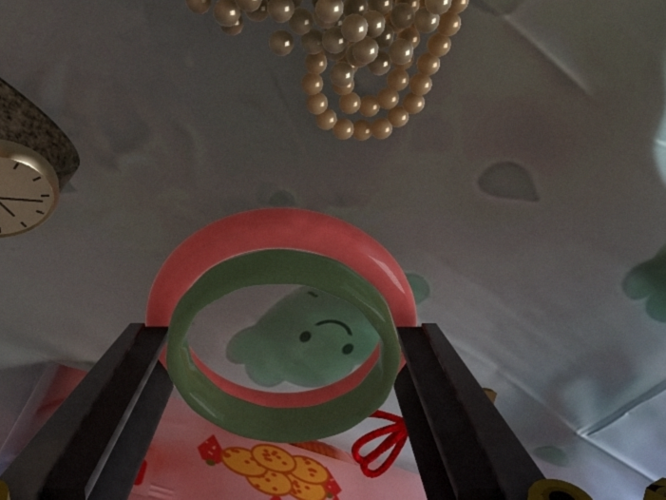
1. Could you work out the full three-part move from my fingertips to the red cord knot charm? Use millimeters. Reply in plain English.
The end effector reaches the red cord knot charm with its fingertips after moving 41 millimetres to the right, 41 millimetres down and 12 millimetres forward.
